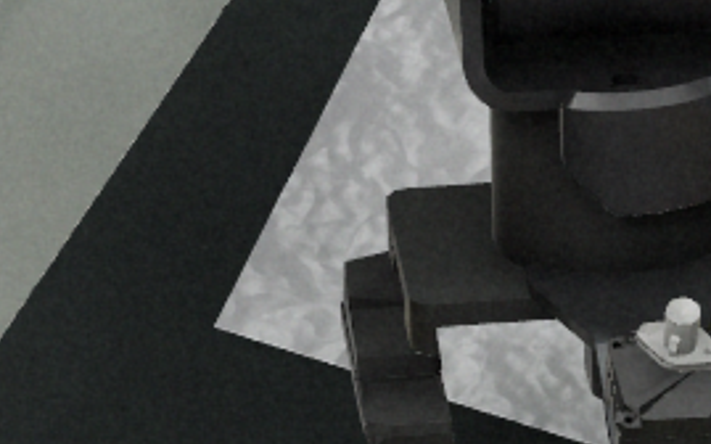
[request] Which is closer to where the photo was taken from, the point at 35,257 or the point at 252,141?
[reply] The point at 252,141, by the look of it.
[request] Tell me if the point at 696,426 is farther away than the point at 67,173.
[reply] no
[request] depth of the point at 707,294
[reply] Depth: 1.21 meters.
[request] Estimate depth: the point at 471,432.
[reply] The point at 471,432 sits about 1.37 meters away.
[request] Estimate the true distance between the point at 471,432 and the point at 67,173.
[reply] Close to 0.90 meters.
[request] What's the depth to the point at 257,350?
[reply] That's 1.39 meters.
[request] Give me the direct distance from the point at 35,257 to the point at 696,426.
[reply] Estimated: 1.17 meters.
